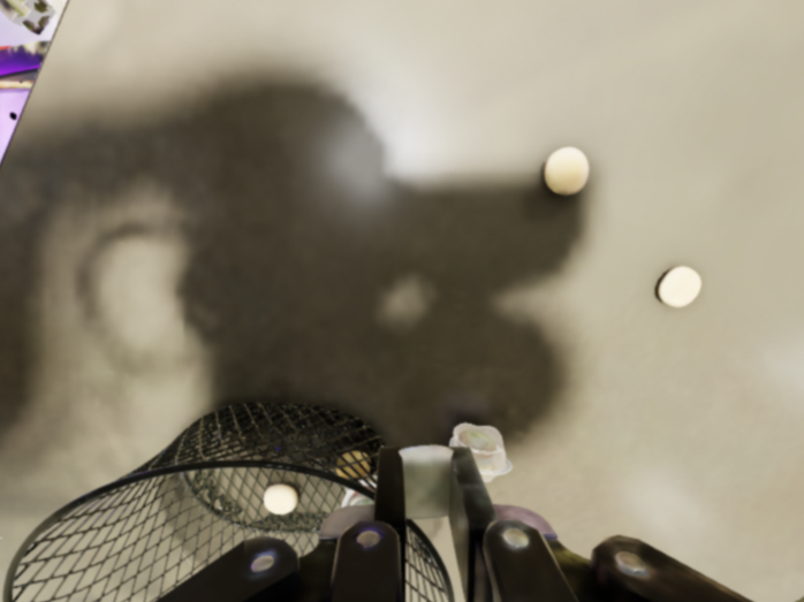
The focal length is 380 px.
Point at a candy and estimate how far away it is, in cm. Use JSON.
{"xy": [563, 164], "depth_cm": 19.5}
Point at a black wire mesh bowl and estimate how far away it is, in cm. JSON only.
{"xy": [211, 463], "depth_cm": 14.1}
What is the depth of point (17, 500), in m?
0.276
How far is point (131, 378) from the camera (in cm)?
24.4
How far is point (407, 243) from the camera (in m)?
0.217
